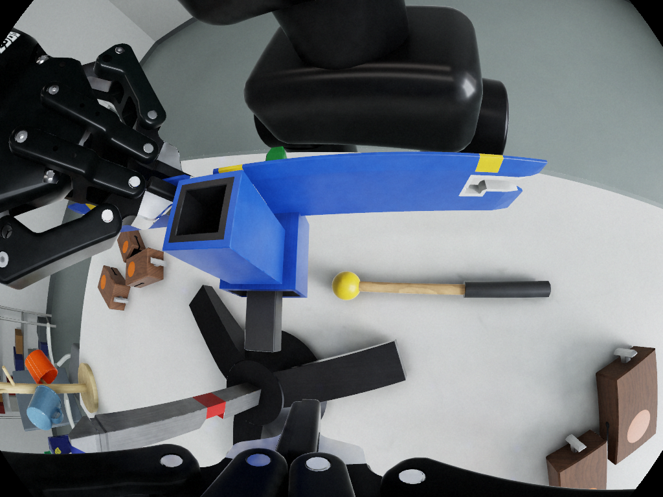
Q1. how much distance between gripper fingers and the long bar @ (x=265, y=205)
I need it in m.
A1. Roughly 0.085 metres

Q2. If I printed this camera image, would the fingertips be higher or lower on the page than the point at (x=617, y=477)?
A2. Higher

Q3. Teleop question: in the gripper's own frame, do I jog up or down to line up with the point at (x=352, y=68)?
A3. Up

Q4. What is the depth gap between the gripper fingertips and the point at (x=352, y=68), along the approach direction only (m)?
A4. Roughly 0.087 metres

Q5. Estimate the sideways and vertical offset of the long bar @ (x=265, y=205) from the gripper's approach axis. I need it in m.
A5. Left by 0.017 metres, up by 0.083 metres

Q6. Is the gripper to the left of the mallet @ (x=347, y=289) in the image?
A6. Yes

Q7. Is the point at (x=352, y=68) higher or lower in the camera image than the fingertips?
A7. Higher

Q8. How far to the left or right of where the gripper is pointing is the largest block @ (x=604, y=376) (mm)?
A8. Right by 233 millimetres

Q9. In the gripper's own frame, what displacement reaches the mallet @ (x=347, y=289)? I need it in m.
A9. Right by 0.021 metres, up by 0.050 metres, forward by 0.116 metres

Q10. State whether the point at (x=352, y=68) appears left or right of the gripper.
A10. Right

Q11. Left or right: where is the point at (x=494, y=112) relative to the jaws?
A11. Right

